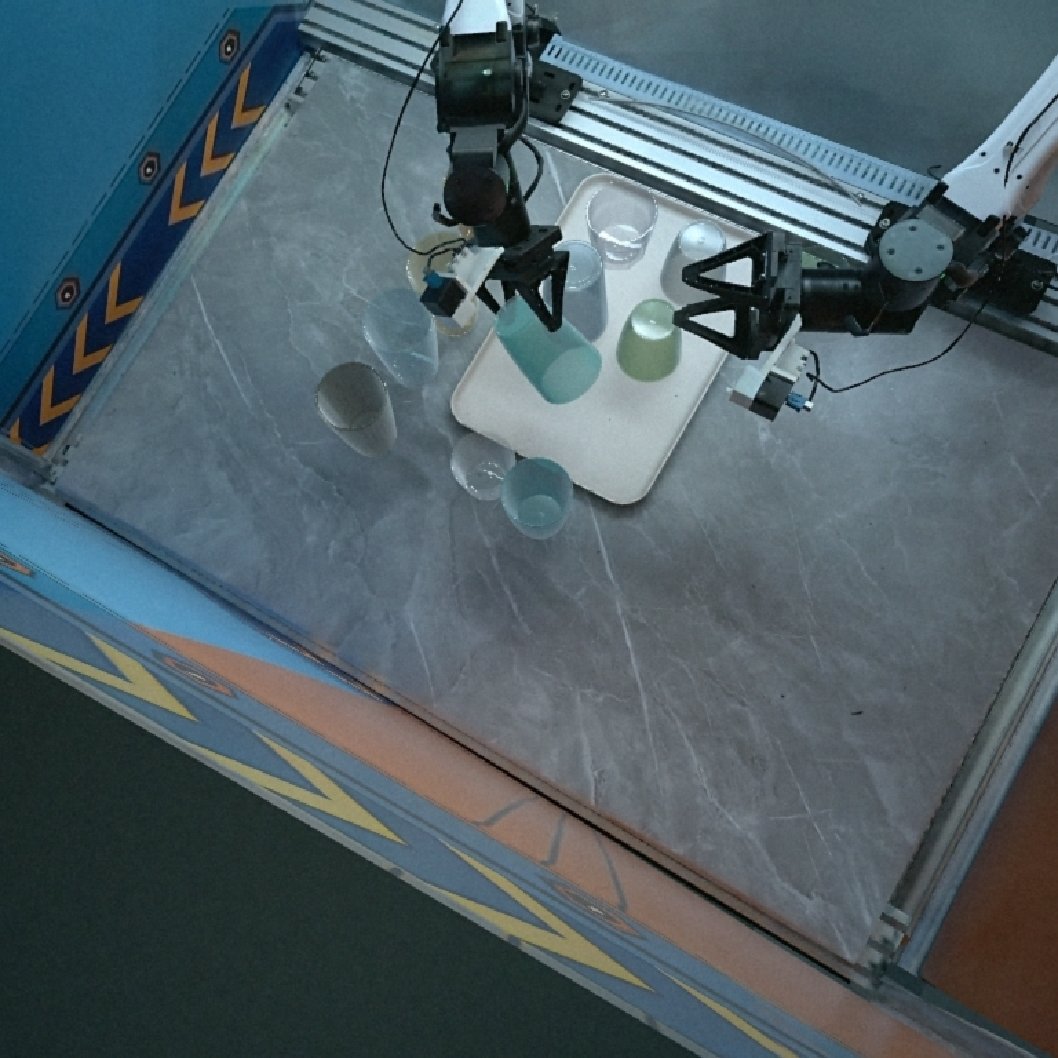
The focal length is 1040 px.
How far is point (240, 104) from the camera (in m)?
1.46
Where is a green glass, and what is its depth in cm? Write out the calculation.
Location: (645, 354)
Edge pixels: (618, 340), (681, 340)
Size in the image = 681 - 618 = 63 px
Real size ~ 7.2 cm
Distance from the camera = focal length * real size / size in the image = 1040 * 7.2 / 63 = 118.9 cm
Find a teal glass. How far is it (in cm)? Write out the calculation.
Location: (566, 358)
Edge pixels: (502, 305), (587, 391)
Size in the image = sqrt((587 - 502)**2 + (391 - 305)**2) = 121 px
Real size ~ 13.2 cm
Distance from the camera = focal length * real size / size in the image = 1040 * 13.2 / 121 = 113.5 cm
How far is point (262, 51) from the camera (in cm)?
144.0
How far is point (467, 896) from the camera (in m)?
0.30
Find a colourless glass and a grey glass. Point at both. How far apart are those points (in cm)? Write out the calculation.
Colourless glass: at (617, 223), depth ~ 131.2 cm
Grey glass: at (340, 394), depth ~ 125.5 cm
Offset in the image plane ~ 41.2 cm
Depth offset = 131.2 - 125.5 = 5.7 cm
Distance = sqrt(offset in the image plane**2 + depth offset**2) = sqrt(41.2**2 + 5.7**2) = 41.6 cm
